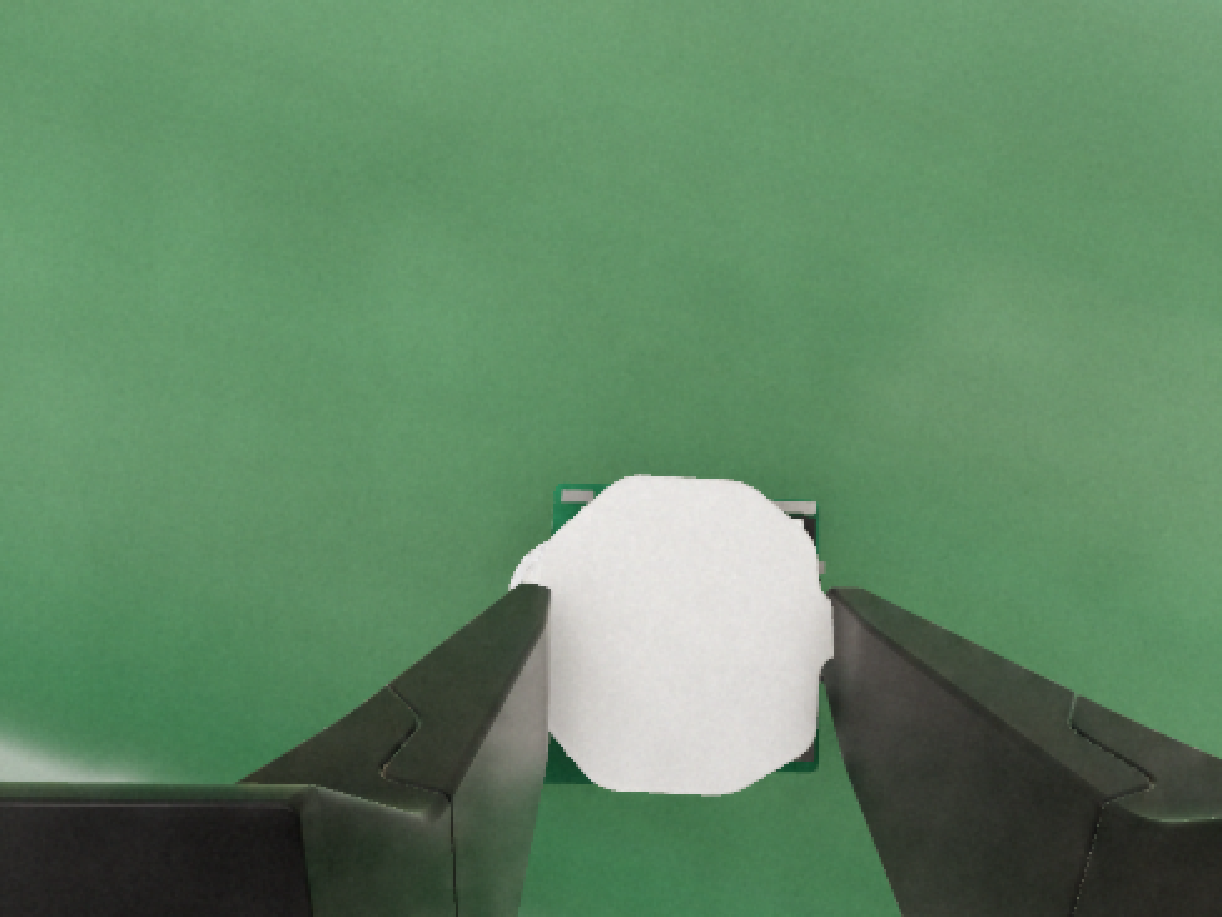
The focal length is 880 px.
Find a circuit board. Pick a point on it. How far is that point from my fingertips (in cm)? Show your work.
Where the fingertips would meet: at (670, 625), depth ~ 11.1 cm
Circuit board: at (717, 662), depth ~ 10.4 cm
Ahead = object depth - fingertip depth = 10.4 - 11.1 = -0.7 cm
Right of the fingertips ~ 0.5 cm
Down from the fingertips ~ 0.3 cm
Distance = sqrt(ahead**2 + right**2 + down**2) = sqrt((-0.7)**2 + 0.5**2 + 0.3**2) = 0.9 cm
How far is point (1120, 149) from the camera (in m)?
0.19
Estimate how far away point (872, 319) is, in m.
0.18
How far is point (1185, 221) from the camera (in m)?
0.19
